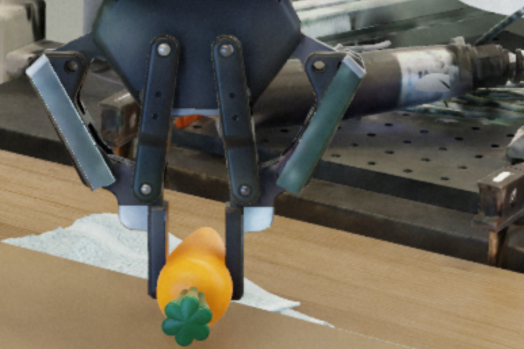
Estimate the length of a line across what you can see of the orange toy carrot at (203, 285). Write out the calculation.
Real size ≈ 3.0 cm
Opposite edges: (157, 292), (231, 281)
Apparent size = √((231 − 157)² + (292 − 281)²) = 75 px
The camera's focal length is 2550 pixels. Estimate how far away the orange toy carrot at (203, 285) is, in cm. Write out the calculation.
Depth = focal length × real size ÷ apparent size = 2550 × 3.0 ÷ 75 = 102.0 cm
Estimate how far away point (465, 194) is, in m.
1.55
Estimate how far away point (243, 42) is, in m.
1.01
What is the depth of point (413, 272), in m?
1.47
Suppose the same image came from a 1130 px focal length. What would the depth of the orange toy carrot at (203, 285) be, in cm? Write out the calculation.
Depth = focal length × real size ÷ apparent size = 1130 × 3.0 ÷ 75 = 45.2 cm
